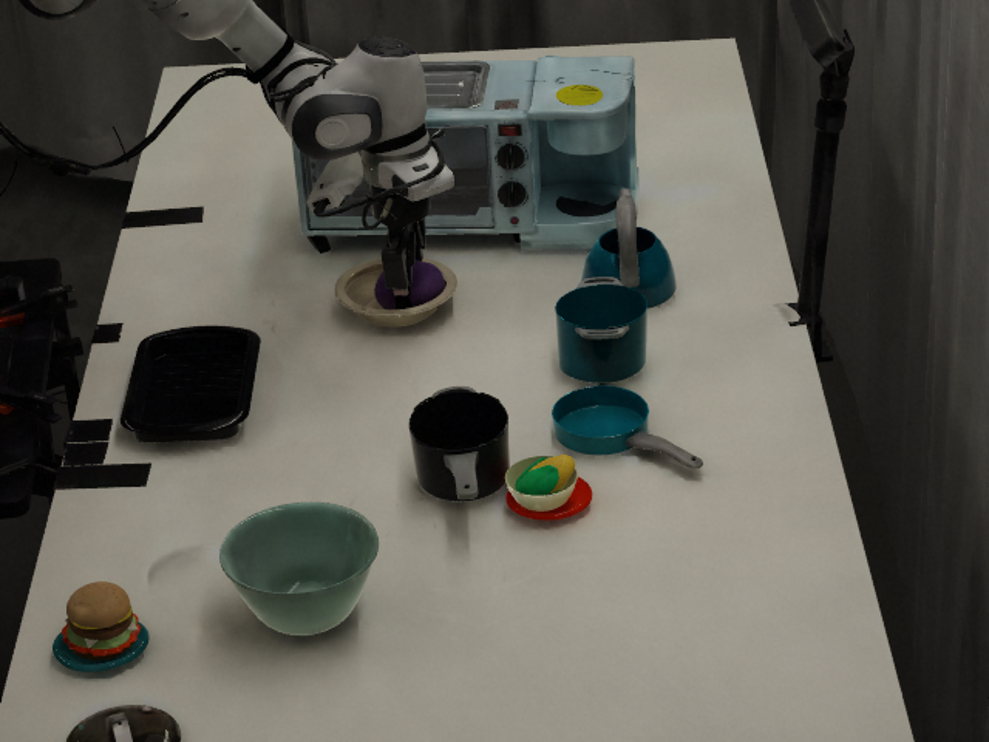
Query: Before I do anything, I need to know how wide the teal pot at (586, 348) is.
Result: Looks like 0.11 m.
